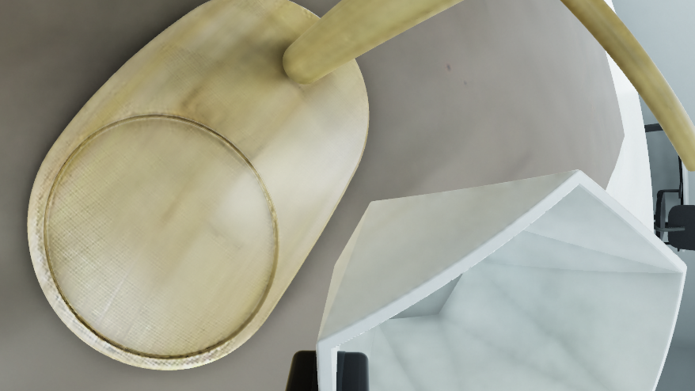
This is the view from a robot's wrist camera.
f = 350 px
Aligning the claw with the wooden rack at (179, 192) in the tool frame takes 0.08 m to the left and 0.03 m up.
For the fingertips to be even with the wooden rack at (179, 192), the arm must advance 0.09 m.
